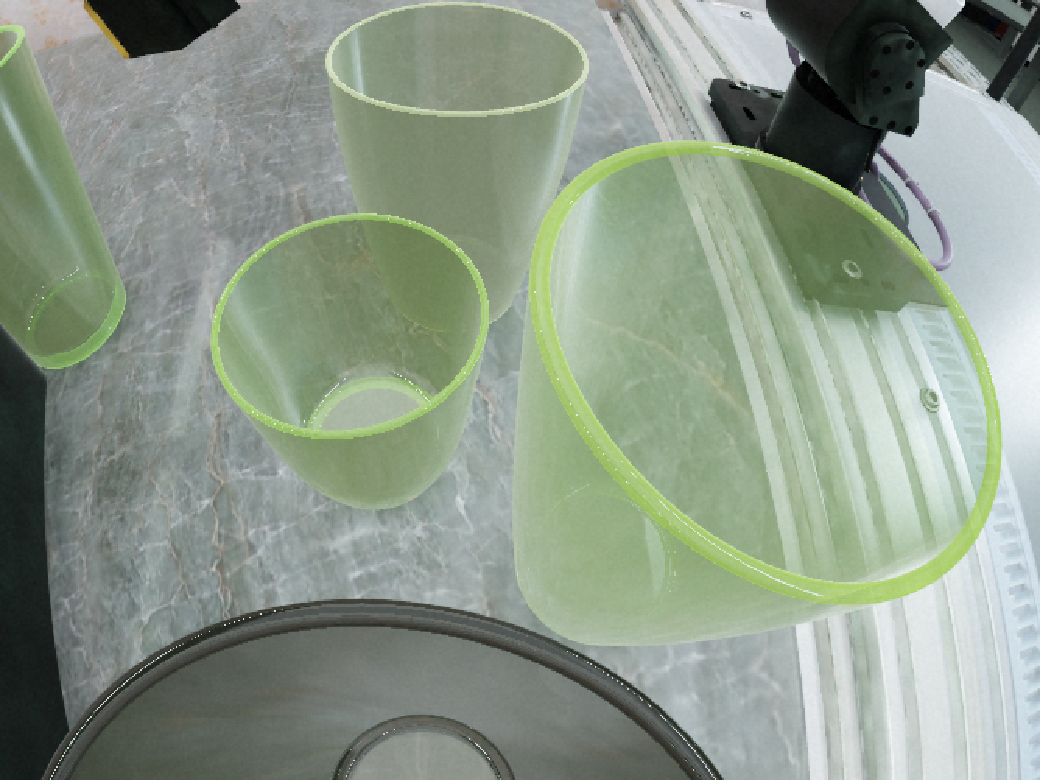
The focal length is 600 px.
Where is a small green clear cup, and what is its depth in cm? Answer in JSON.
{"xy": [390, 340], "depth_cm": 21.2}
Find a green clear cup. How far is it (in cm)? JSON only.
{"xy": [659, 422], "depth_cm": 17.4}
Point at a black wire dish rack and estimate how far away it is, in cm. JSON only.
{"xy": [0, 738], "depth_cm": 11.0}
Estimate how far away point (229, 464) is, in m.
0.213
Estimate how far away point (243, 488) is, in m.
0.210
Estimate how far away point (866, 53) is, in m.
0.180
